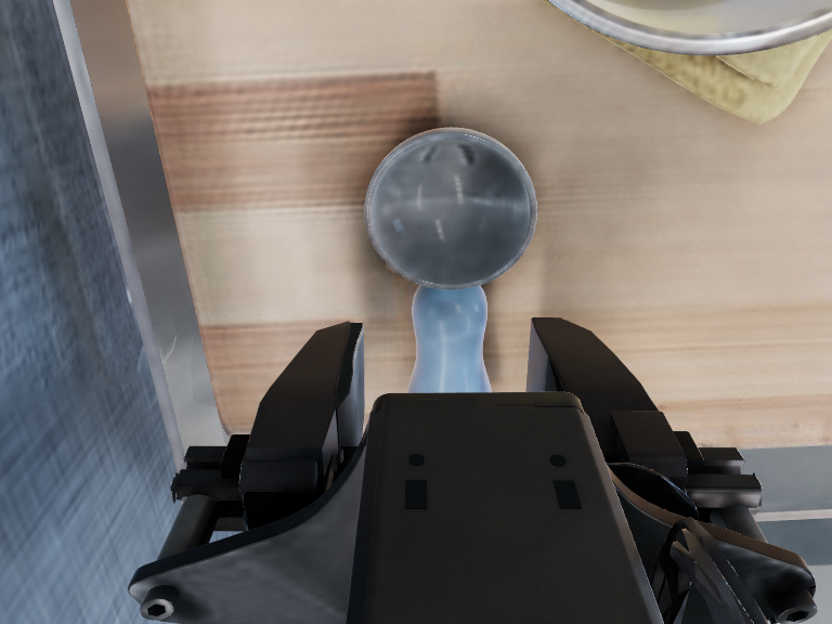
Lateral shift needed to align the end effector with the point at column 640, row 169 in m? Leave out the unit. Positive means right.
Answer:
0.045
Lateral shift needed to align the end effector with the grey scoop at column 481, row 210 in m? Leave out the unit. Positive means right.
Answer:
0.008
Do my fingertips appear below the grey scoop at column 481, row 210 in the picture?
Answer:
yes
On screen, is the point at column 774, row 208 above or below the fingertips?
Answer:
above
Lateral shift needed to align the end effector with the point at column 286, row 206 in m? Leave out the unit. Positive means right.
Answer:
-0.038
